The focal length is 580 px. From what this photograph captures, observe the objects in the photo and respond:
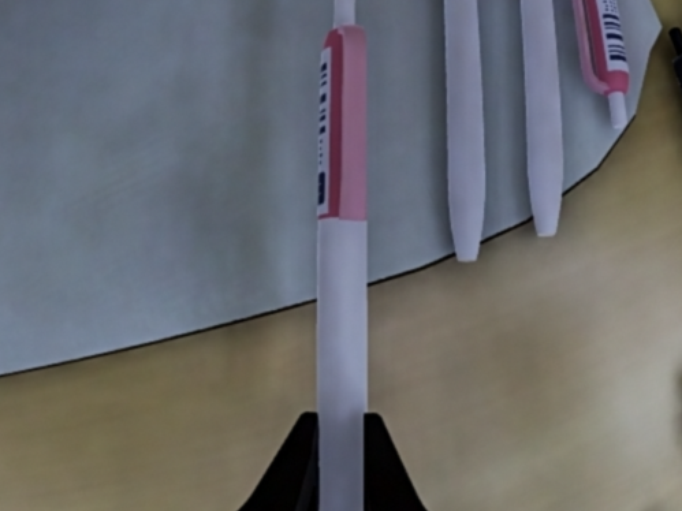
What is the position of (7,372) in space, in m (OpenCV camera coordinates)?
(-0.105, 0.041, 0.163)

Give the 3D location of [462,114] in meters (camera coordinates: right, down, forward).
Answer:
(0.035, -0.040, 0.160)

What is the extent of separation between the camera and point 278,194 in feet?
0.554

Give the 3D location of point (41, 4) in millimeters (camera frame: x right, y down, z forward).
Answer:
(-113, -88, 182)

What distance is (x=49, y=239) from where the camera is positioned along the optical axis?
169 mm

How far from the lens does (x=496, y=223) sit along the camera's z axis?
166 mm

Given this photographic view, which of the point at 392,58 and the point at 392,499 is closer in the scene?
the point at 392,499

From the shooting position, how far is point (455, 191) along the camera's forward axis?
0.158 metres

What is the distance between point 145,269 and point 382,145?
80 mm

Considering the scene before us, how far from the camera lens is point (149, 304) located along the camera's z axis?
0.165m

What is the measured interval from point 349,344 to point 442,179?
7.0 cm

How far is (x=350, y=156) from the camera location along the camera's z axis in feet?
0.388

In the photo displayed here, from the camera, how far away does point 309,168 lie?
6.68 inches

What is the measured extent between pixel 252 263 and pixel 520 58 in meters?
0.106

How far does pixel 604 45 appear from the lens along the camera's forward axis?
0.535 ft

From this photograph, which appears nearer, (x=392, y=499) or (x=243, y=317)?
(x=392, y=499)

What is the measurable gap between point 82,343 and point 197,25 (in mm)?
109

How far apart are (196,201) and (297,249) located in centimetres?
3.4

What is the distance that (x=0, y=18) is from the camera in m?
0.182

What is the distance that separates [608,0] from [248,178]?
13.1 cm
